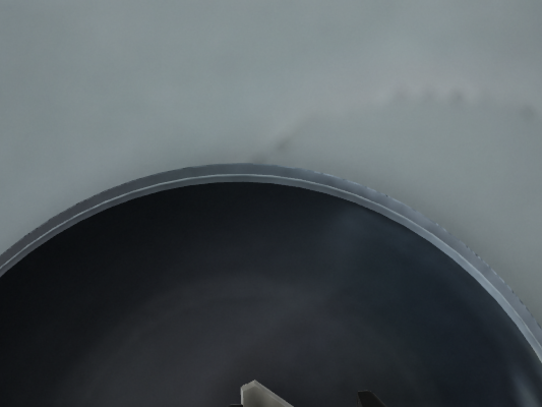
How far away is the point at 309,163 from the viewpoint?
153 millimetres

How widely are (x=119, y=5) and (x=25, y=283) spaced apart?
9.3cm

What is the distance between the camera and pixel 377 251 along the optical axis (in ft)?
0.417

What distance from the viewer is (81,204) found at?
0.115 meters

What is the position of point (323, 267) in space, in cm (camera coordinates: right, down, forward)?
(1.4, 1.6, 13.8)

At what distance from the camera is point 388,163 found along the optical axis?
0.152 meters

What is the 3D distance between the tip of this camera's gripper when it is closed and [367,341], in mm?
35

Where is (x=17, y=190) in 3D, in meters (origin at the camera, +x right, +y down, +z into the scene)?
(-0.071, -0.004, 0.154)

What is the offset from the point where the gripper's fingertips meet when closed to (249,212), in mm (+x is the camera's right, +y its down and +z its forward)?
(-11, -43, 19)

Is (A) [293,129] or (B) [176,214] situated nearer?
(B) [176,214]

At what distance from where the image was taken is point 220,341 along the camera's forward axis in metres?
0.139

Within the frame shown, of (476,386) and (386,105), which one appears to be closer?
(476,386)

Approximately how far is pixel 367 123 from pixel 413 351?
6.5 centimetres

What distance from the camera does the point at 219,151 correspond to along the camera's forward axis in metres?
0.155

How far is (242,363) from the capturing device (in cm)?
13.8

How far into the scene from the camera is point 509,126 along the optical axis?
15.4 cm

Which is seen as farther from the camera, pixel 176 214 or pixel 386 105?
pixel 386 105

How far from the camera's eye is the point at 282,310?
0.141 m

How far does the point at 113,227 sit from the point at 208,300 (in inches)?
1.36

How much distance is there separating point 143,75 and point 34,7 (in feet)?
0.138

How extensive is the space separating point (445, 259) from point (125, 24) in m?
0.119

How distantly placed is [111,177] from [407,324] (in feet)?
0.297

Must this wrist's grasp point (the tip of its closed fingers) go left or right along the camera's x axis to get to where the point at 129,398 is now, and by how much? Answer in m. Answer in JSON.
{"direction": "left", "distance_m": 0.042}

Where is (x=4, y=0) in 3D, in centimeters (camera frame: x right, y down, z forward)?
(-8.2, -6.3, 16.9)
